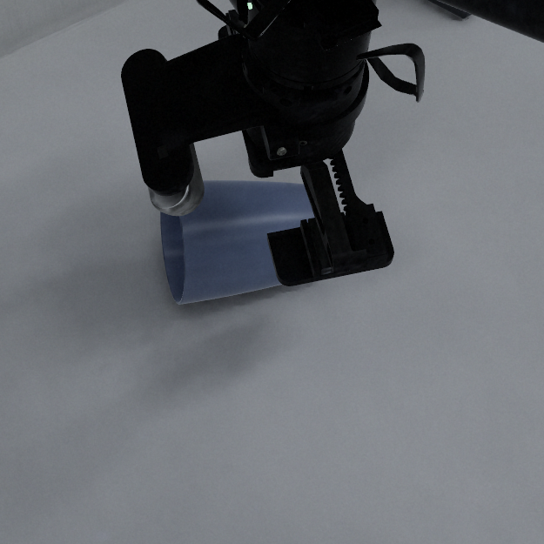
Prompt: I'm trying to figure out if the spot at pixel (263,139) or the spot at pixel (432,147) is closer to the camera. Which?
A: the spot at pixel (432,147)
B: the spot at pixel (263,139)
Response: B

Prompt: How far is the spot at pixel (109,137) from me, looking through this camera?
A: 153 centimeters
B: 76 centimeters
Response: B

Prompt: Estimate the real-world distance between the spot at pixel (33,102) and the spot at pixel (263,139).
A: 36 centimeters
B: 15 centimeters
C: 23 centimeters
Response: A

Prompt: The spot at pixel (432,147) from the spot at pixel (95,197), distance?
A: 37 centimeters
B: 26 centimeters
Response: B

Prompt: What is the distance between the camera and the spot at pixel (230,73)?
A: 81 centimeters
B: 47 centimeters
Response: B

Prompt: What depth would a depth sensor at the camera report for the spot at pixel (33,102)?
A: 79 centimeters
B: 38 centimeters
C: 333 centimeters
D: 162 centimeters
Response: A

Prompt: The spot at pixel (55,206) — depth?
A: 70 centimeters
B: 36 centimeters
Response: A

Prompt: How far is the spot at pixel (109,137) to the spot at pixel (55,206)?
A: 8 centimeters
B: 5 centimeters
Response: A

